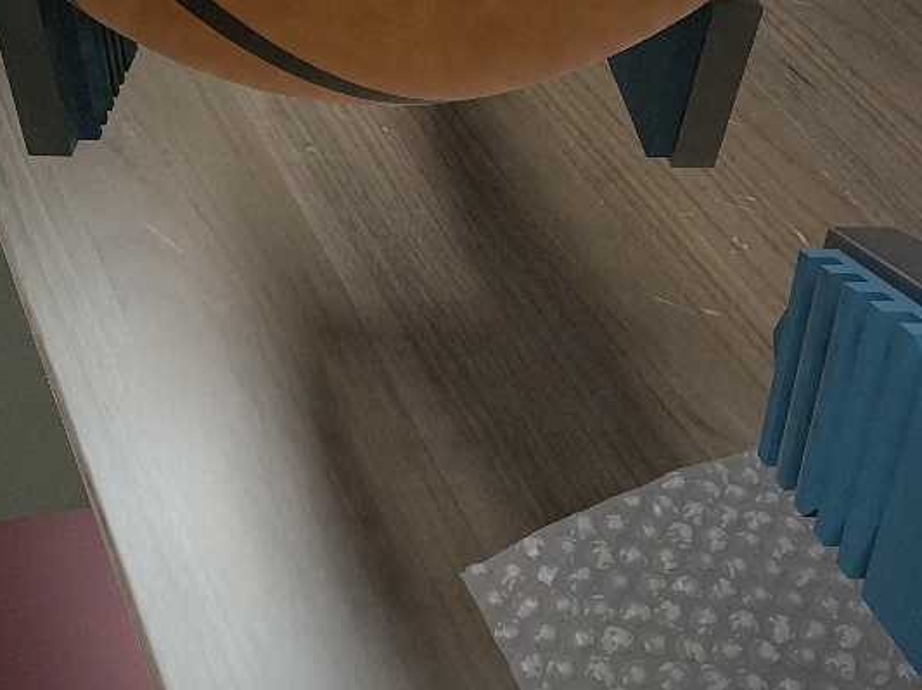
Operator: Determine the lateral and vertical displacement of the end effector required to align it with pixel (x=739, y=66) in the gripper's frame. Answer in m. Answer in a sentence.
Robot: To center pixel (x=739, y=66) on the tool axis, the gripper moves 0.047 m right and 0.019 m up.
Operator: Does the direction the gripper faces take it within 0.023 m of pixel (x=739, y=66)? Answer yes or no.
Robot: No.
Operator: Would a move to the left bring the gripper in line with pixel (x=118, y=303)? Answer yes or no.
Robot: Yes.
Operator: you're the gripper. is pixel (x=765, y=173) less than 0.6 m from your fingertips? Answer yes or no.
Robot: Yes.
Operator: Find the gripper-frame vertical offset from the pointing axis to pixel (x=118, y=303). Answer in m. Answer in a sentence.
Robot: The gripper's vertical error to pixel (x=118, y=303), expressed in its own frame, is 0.092 m down.
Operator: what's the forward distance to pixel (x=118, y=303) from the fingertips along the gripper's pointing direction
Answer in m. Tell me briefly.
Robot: Around 0.243 m forward.
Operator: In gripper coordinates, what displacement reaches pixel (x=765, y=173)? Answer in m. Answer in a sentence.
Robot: It's 0.162 m right, 0.056 m down and 0.298 m forward.
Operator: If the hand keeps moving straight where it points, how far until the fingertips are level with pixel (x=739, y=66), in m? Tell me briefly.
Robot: Close to 0.044 m.
